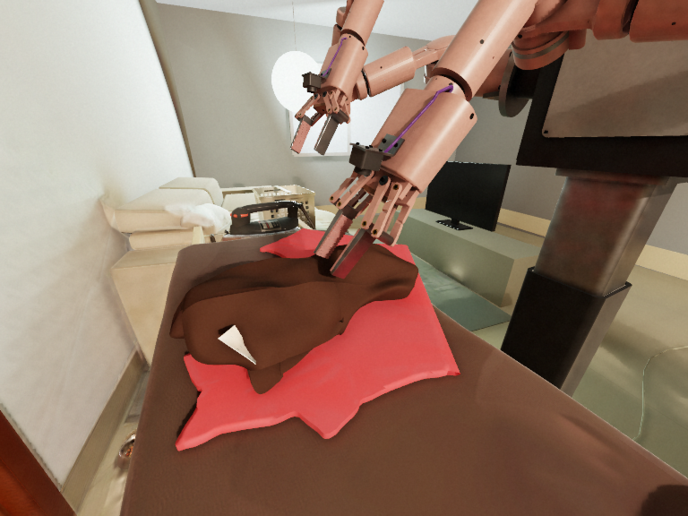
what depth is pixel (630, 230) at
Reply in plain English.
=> Along the camera's viewing axis, pixel (630, 230) is 434 millimeters out.
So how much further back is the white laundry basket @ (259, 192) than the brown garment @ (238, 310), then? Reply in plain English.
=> Measured from the camera, the white laundry basket @ (259, 192) sits behind the brown garment @ (238, 310) by 1398 millimeters.
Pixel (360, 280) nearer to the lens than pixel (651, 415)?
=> yes
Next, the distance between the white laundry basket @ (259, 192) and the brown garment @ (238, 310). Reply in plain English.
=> The 3D distance between the white laundry basket @ (259, 192) and the brown garment @ (238, 310) comes to 1539 millimeters.
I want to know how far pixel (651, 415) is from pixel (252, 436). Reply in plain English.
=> As the crow flies, pixel (651, 415) to pixel (252, 436) is 1912 millimeters.
